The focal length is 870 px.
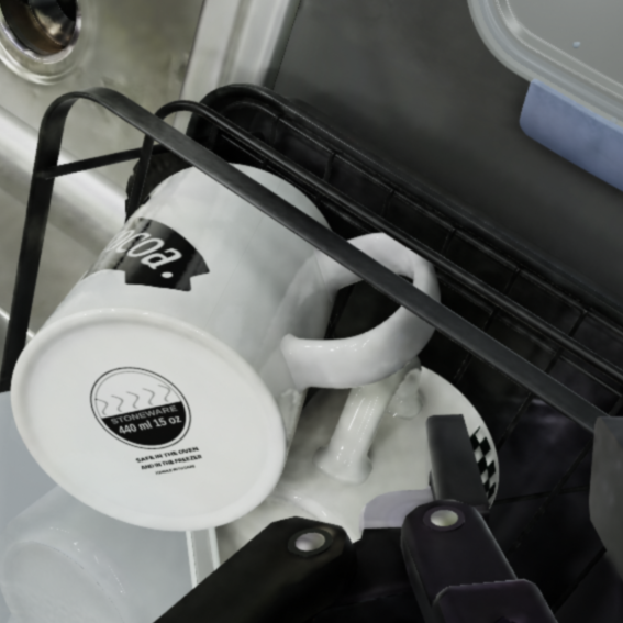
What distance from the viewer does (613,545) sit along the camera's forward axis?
152 mm

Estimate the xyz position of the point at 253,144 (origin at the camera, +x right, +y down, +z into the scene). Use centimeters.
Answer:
(-2.0, -5.8, 29.8)

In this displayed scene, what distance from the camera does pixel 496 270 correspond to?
0.340 meters

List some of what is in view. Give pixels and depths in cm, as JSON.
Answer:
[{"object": "white mug", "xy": [180, 421], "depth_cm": 26.2}, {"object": "black dish rack", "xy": [525, 373], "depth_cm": 23.2}]

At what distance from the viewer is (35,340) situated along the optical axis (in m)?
0.254

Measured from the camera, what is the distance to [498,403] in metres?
0.369

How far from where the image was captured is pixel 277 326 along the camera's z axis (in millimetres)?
267

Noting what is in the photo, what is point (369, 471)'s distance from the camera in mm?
293

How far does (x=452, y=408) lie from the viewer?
1.080 feet

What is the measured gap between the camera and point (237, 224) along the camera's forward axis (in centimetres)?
28.9

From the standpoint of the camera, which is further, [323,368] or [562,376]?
[562,376]

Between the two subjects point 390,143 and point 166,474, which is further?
point 390,143

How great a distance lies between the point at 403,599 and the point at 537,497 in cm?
28.0

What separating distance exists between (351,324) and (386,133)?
8.8 centimetres

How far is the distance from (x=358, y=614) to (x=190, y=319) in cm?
14.1

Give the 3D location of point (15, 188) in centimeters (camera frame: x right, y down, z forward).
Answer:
(-22.2, -9.3, 66.1)

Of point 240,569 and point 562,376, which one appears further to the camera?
point 562,376

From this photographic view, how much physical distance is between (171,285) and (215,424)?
0.043m
